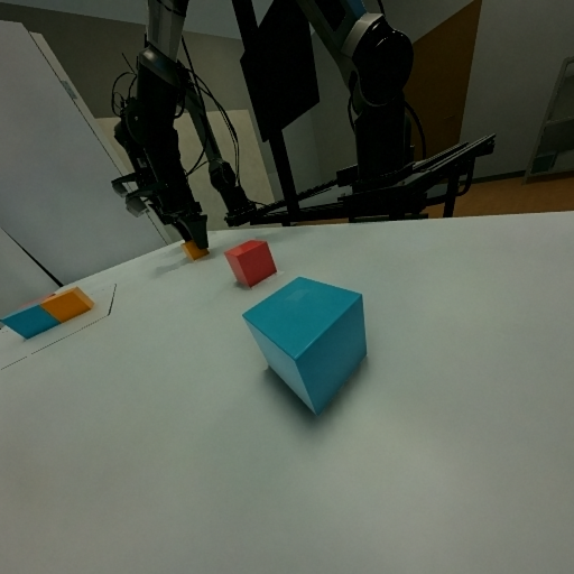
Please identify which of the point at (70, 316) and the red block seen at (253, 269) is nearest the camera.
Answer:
the red block seen at (253, 269)
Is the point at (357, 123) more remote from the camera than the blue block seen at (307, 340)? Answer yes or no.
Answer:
yes
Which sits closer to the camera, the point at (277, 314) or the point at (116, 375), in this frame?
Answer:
the point at (277, 314)
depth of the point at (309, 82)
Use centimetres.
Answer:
approx. 40.3 cm
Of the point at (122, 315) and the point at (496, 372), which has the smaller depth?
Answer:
the point at (496, 372)
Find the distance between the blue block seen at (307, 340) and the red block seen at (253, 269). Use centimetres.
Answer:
approx. 14.8 cm
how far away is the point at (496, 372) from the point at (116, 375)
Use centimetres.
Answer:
approx. 23.2 cm
